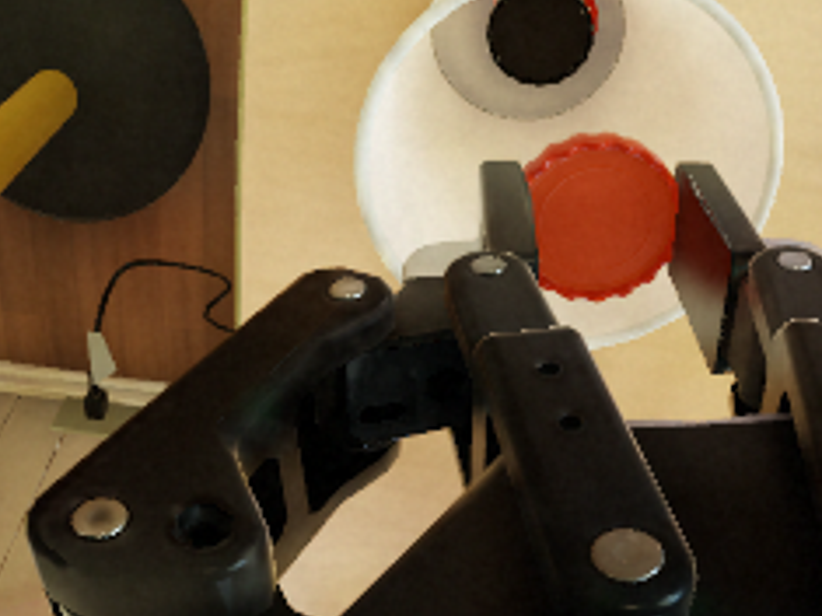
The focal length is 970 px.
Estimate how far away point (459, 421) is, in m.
0.128
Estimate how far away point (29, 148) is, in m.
0.866
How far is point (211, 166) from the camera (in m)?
1.095
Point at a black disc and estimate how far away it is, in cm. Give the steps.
Pixel: (526, 26)
Opposite edges: (486, 33), (594, 33)
Apparent span = 594 - 486 = 108 px
True span ≈ 3.2 cm
Depth = focal length * true span / apparent span = 970 * 3.2 / 108 = 28.7 cm
